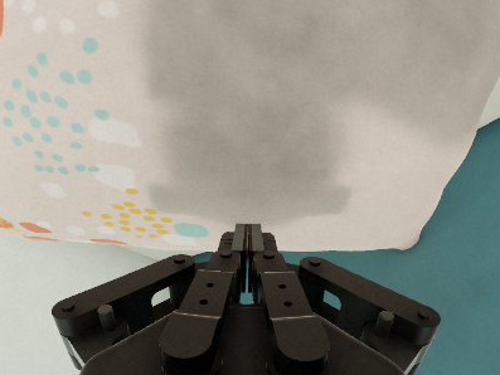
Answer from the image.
### How would the gripper need to translate, in its own coordinates, for its tips to touch the spot at (127, 198)?
79 mm left, 18 mm up, 28 mm forward.

### how far do my fingers have to go to hit the spot at (446, 256), each way
264 mm right, 87 mm down, 140 mm forward.

